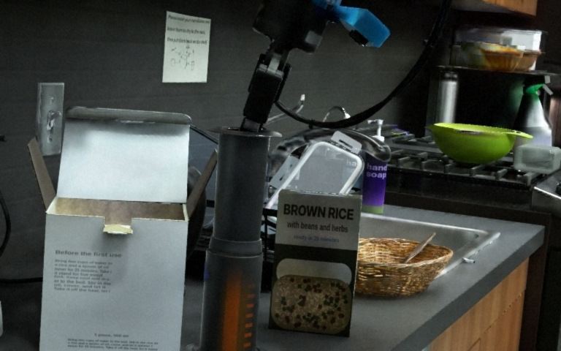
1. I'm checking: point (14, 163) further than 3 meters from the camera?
No.
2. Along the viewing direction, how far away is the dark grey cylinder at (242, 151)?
1.15 meters.
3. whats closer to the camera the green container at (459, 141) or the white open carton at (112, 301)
The white open carton.
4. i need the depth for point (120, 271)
1.18 meters.
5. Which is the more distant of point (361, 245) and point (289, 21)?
Point (361, 245).
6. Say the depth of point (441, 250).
1.68 meters.
